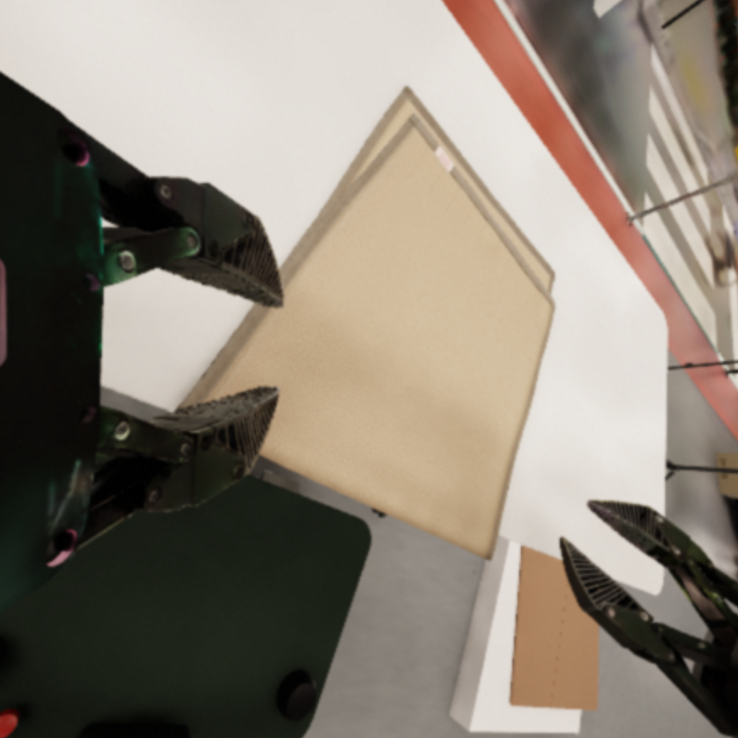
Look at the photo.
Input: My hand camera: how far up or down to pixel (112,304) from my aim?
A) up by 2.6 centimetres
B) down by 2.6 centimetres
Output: A
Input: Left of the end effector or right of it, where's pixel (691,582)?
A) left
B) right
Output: B
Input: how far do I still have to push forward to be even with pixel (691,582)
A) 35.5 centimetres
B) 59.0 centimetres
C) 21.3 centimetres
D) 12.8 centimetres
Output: D
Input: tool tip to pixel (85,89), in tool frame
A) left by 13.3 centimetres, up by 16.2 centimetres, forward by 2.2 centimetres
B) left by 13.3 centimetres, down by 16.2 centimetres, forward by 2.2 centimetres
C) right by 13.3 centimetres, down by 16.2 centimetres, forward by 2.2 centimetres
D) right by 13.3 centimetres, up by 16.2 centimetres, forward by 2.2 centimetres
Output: A
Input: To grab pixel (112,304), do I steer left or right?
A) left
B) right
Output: A
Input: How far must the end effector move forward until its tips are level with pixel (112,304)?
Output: 1.6 centimetres
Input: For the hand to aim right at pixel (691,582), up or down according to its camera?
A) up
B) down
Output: B
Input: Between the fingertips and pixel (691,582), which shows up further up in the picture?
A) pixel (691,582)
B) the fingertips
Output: B
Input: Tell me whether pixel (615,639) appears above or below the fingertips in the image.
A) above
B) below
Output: B
